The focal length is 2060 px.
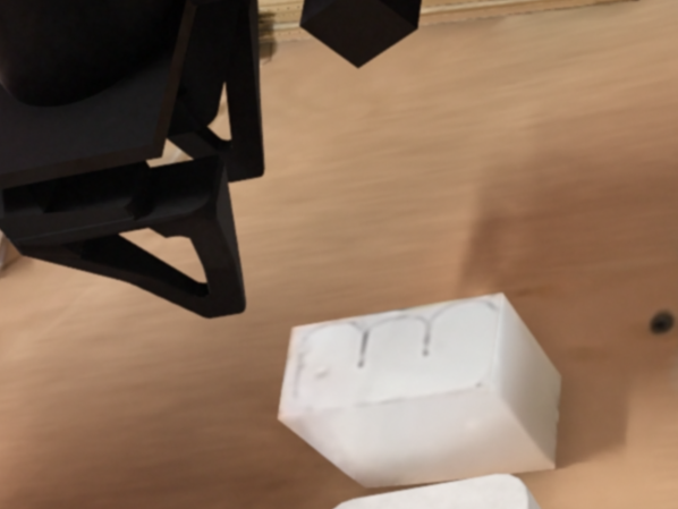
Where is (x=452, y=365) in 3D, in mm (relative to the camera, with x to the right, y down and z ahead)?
(37, 36, 664)

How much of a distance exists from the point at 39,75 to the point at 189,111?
0.147ft

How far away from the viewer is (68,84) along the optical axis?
1.912ft

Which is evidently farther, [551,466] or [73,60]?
[551,466]

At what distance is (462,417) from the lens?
66.5 centimetres

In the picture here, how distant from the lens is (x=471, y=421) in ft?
2.186

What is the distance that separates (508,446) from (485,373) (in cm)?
3.4

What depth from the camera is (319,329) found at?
2.287 ft

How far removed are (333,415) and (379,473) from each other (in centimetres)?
4.0

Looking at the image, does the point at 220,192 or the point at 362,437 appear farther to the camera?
the point at 362,437

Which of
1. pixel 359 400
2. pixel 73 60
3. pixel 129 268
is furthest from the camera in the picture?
pixel 359 400

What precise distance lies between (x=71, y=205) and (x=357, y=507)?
139 millimetres

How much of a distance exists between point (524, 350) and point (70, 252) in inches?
6.35

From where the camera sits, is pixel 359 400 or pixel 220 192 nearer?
pixel 220 192

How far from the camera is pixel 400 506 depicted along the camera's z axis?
0.648 m

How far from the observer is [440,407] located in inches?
26.02

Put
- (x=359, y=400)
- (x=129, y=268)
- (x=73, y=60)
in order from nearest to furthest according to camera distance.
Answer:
(x=73, y=60) → (x=129, y=268) → (x=359, y=400)

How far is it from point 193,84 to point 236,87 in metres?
0.069

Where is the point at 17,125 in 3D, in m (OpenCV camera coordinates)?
(-0.092, -0.037, 0.592)

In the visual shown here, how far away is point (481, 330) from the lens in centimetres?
66.8

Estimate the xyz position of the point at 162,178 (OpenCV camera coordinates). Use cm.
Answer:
(-5.1, -2.2, 59.7)

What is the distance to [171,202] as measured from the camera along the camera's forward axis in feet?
1.933

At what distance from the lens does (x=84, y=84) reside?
22.97 inches
